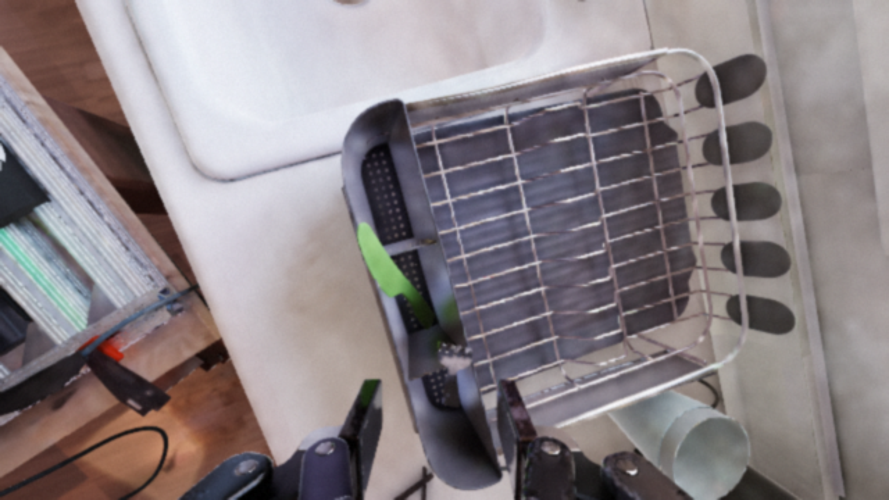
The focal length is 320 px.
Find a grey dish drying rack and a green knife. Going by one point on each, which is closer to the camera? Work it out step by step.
Grey dish drying rack: pixel (513, 217), depth ≈ 37.6 cm
Green knife: pixel (379, 271), depth ≈ 22.4 cm
Comparison: 22.4 < 37.6
Answer: green knife
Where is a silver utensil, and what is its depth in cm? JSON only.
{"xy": [447, 357], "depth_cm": 24.3}
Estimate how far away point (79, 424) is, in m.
0.399
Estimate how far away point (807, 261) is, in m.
0.365
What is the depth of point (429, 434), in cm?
28.1
